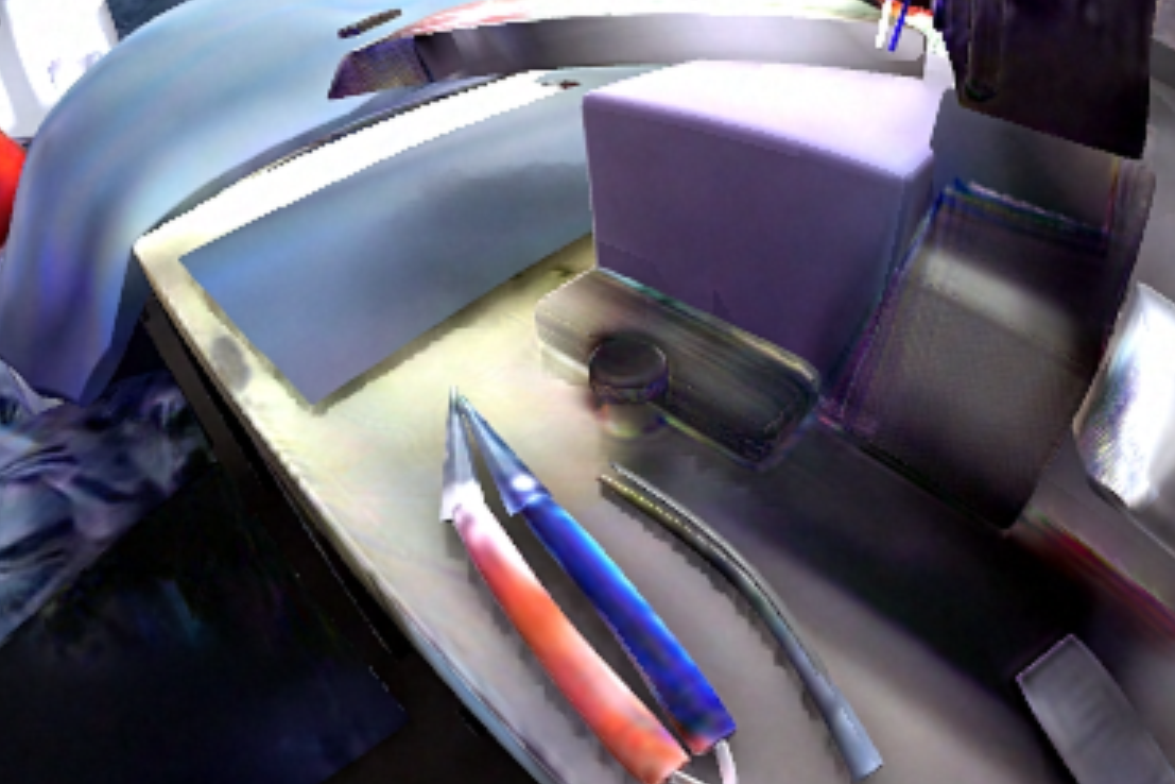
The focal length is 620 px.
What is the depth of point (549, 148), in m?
0.34
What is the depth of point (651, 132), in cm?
15.9
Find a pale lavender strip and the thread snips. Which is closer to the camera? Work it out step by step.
Pale lavender strip: at (1090, 734), depth: about 8.2 cm
Thread snips: at (676, 683), depth: about 11.6 cm
Compare the depths: 8.2 < 11.6
Closer: pale lavender strip
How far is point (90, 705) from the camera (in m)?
0.48
